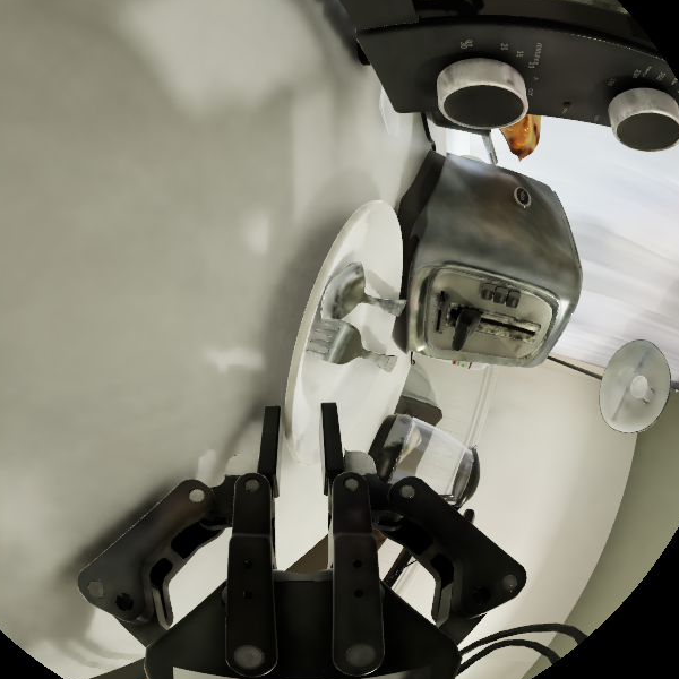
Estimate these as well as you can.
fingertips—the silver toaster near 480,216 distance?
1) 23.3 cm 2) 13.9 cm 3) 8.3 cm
1
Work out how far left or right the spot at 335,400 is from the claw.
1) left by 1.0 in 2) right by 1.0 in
2
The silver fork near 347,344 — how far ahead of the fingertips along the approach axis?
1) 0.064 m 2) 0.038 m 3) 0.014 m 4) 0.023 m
1
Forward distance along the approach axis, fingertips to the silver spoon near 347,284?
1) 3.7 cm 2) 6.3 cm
2
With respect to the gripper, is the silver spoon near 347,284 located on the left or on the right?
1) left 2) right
2
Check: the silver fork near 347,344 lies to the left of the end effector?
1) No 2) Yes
1
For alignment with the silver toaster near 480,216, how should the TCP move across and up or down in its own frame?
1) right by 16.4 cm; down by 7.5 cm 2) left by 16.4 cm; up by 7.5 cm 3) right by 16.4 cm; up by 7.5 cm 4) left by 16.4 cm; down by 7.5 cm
3
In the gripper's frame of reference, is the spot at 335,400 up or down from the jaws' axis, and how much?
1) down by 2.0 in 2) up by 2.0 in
1
